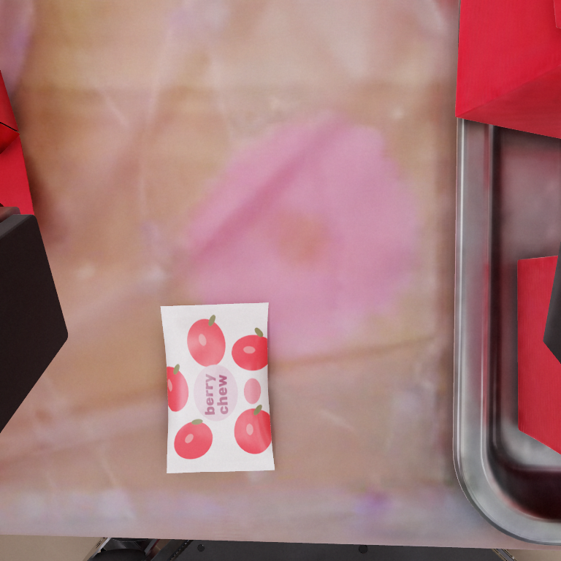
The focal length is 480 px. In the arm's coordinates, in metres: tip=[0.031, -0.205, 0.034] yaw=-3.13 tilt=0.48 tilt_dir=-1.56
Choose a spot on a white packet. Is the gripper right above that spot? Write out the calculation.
White packet: pixel (224, 440)
Where the gripper would land: (296, 278)
Error right in the picture: about -0.029 m
Error up in the picture: about -0.063 m
Picture right, in the arm's axes = (cos(yaw), sin(yaw)) = (cos(-3.13), sin(-3.13)) = (-1.000, -0.012)
Picture up, in the arm's axes = (-sin(yaw), cos(yaw)) = (0.012, -1.000)
Move = error right * picture right + error up * picture up = -0.029 * (-1.000, -0.012) + (-0.063) * (0.012, -1.000) = (0.028, 0.063) m
New position = tip + move = (0.031, -0.205) + (0.028, 0.063) = (0.059, -0.142) m
Distance to move = sqrt(0.028^2 + 0.063^2) = 0.069 m
Lined up (within 0.02 m)? 0.069 >= 0.02, so no
